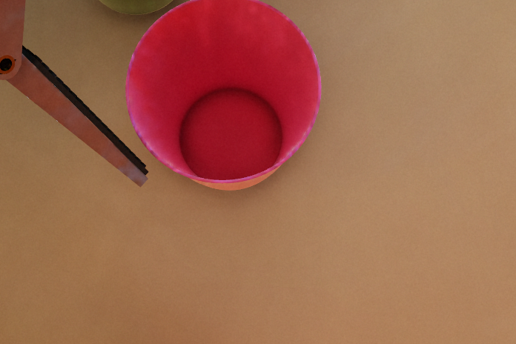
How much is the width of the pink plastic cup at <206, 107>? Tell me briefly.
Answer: That'd be about 7.8 centimetres.
